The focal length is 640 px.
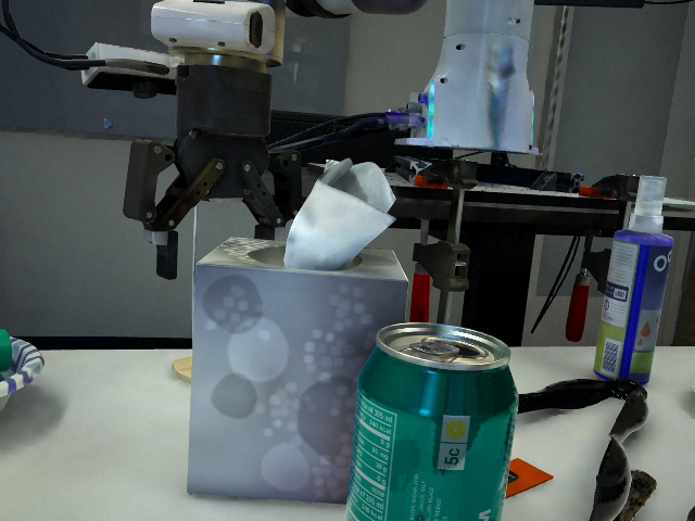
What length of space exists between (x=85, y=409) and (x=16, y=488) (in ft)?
0.345

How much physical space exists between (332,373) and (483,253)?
464 mm

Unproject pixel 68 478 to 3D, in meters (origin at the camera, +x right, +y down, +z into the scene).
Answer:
(-0.158, 0.123, 0.363)

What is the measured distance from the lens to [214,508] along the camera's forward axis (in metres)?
0.345

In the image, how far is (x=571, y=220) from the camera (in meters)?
0.698

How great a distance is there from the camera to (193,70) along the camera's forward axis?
1.538 ft

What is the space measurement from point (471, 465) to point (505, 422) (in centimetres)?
2.0

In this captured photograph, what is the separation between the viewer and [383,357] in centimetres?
24.9

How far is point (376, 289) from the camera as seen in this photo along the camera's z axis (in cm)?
33.7

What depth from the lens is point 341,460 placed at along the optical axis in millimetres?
353

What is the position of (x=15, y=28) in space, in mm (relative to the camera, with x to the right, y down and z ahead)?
(-243, -170, 471)

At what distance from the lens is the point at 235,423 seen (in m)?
0.349

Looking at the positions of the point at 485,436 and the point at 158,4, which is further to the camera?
the point at 158,4

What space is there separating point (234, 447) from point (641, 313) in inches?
15.74

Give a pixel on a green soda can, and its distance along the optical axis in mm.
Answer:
(436,381), 234 mm

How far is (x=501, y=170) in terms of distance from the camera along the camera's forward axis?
91.3 centimetres

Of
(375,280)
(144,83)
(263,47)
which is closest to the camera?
(375,280)

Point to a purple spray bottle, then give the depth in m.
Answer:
[640, 272], 0.571 m

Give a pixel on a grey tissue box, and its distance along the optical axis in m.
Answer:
(279, 372), 0.344 m

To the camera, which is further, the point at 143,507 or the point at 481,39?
the point at 481,39
